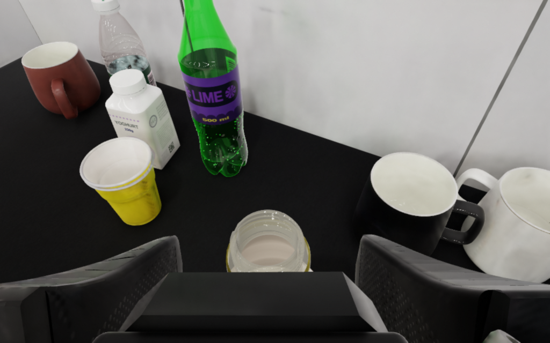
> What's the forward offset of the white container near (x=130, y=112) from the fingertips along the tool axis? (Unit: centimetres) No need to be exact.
30 centimetres
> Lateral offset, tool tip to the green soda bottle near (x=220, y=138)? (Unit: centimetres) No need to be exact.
6 centimetres to the left
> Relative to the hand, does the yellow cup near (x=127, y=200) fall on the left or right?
Left
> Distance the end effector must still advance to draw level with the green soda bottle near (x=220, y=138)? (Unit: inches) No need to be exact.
12 inches
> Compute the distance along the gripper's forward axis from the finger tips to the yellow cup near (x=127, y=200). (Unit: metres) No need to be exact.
0.25 metres
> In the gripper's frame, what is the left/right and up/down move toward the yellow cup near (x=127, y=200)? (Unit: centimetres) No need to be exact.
16 centimetres to the left / 5 centimetres down
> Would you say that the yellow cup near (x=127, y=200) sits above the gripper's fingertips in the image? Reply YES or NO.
YES
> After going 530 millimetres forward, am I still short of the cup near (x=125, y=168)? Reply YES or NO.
NO
